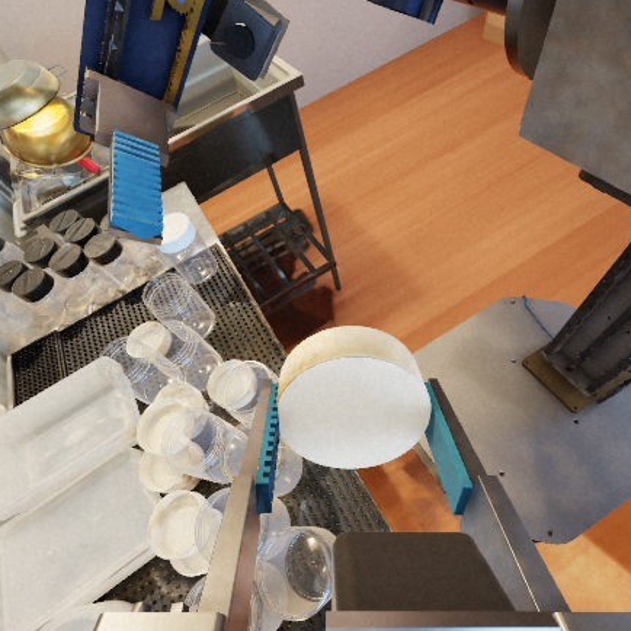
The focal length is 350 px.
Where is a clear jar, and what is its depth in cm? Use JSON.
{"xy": [189, 433], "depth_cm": 39.2}
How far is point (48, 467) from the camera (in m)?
0.440
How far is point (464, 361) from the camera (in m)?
0.986
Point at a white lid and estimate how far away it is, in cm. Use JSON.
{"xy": [361, 384], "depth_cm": 12.9}
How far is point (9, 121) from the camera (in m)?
0.754
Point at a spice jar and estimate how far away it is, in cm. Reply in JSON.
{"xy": [90, 281], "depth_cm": 57.3}
